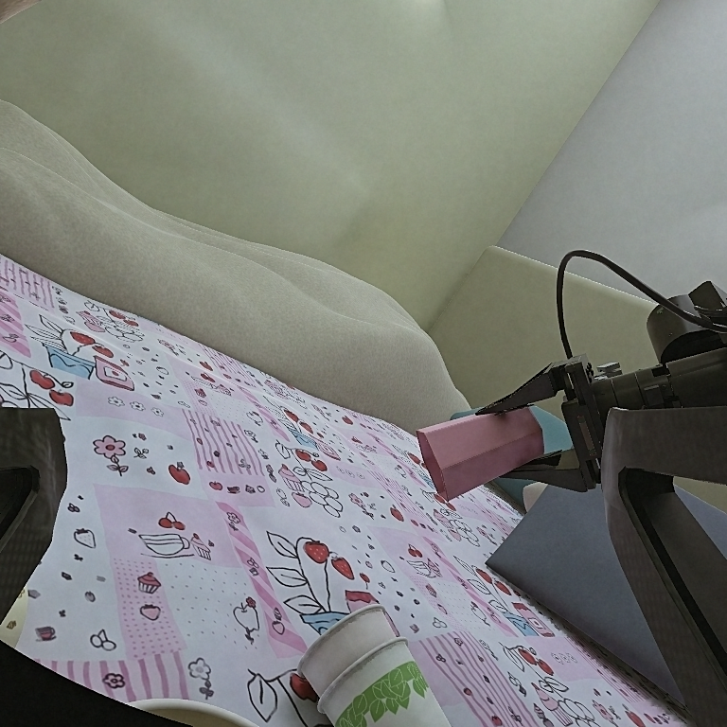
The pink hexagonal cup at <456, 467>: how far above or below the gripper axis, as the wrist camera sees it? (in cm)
16.4 down
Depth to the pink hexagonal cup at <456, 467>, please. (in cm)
45.9
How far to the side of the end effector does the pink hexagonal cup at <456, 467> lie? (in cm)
8.4 right
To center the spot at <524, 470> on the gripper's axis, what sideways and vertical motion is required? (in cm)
14.5 right and 17.4 down
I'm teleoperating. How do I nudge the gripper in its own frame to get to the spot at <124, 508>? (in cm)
18.4 left, 18.7 down and 30.8 forward
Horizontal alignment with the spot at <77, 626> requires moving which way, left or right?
left
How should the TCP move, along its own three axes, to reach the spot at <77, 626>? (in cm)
15.8 left, 18.9 down and 18.0 forward
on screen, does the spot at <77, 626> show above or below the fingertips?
below
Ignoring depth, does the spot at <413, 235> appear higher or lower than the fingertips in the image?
higher
